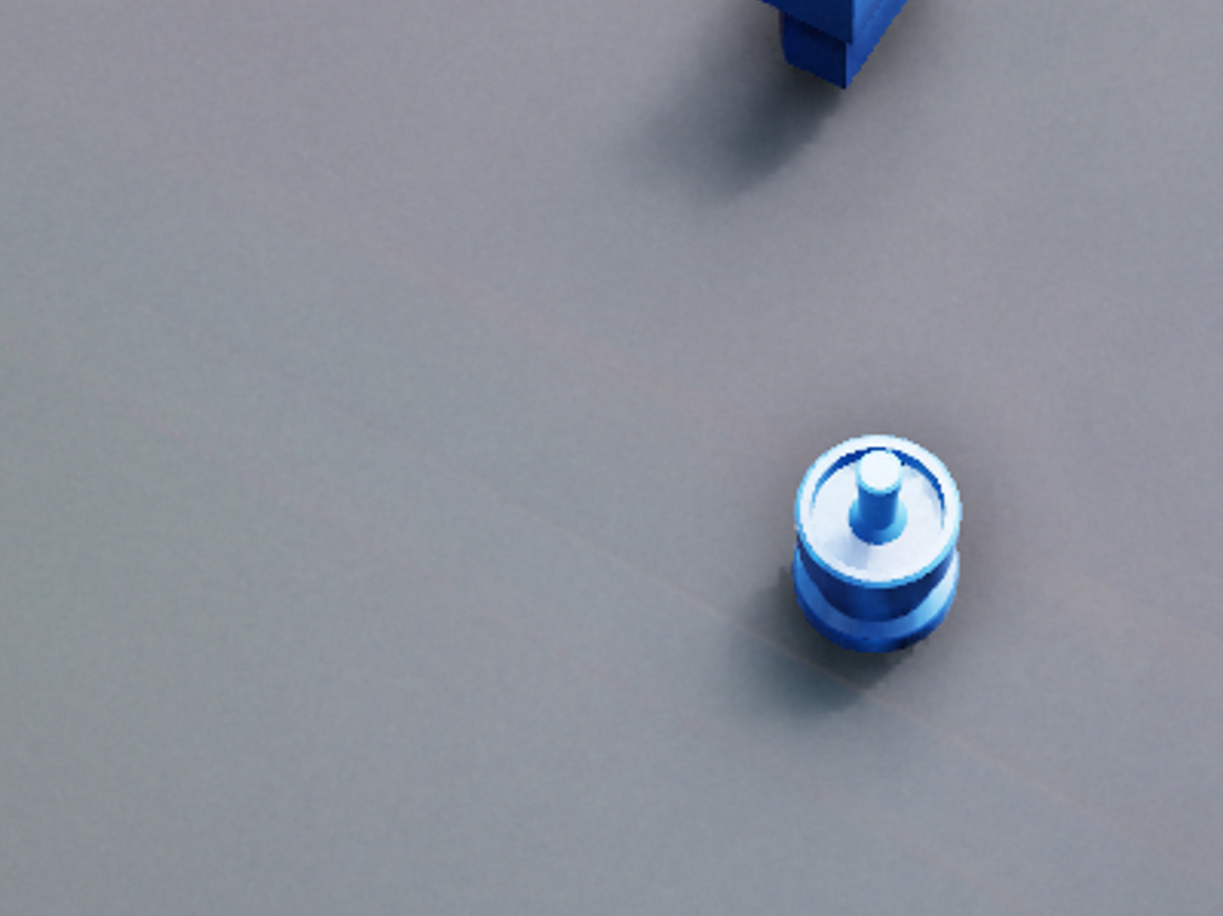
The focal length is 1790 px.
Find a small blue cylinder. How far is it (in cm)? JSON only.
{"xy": [875, 580], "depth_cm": 14.0}
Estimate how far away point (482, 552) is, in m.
0.157
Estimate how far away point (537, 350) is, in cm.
16.3
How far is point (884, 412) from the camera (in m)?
0.160
